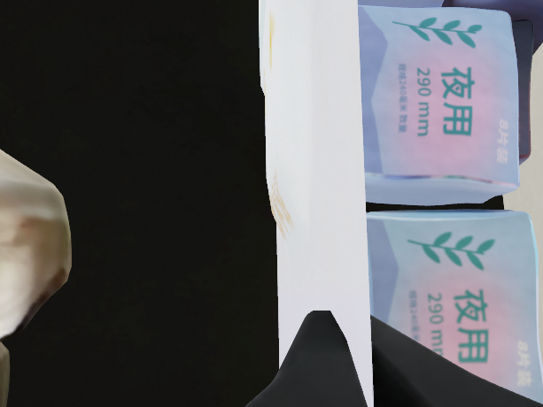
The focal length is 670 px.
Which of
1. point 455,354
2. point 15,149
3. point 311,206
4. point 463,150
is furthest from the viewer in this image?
point 15,149

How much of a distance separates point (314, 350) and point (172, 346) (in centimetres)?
73.8

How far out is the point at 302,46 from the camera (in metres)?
0.13

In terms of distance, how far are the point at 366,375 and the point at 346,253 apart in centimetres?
1.6

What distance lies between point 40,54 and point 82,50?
0.06 metres

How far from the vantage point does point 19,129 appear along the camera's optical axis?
2.757ft

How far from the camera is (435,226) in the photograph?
1.406ft

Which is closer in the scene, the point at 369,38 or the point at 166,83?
the point at 369,38

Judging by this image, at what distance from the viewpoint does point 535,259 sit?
16.65 inches

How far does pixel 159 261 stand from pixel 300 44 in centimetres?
69.8

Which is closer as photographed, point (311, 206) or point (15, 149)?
point (311, 206)

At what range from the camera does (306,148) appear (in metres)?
0.12

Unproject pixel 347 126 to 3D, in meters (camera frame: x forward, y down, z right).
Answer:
(0.080, -0.009, 0.009)

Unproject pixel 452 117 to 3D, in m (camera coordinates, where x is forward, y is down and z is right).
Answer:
(0.450, -0.058, 0.122)

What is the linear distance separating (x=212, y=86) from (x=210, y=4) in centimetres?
11.7

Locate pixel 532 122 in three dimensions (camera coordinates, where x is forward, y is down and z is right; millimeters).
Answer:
(736, -89, 287)

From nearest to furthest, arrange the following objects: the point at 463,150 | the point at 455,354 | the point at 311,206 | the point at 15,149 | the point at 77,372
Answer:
the point at 311,206
the point at 455,354
the point at 463,150
the point at 77,372
the point at 15,149

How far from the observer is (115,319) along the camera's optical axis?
78.7 centimetres

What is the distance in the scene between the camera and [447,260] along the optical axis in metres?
0.42

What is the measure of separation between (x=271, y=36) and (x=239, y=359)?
67.2cm

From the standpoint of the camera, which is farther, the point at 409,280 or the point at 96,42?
the point at 96,42

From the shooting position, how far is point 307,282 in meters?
0.13

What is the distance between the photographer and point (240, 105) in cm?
85.3
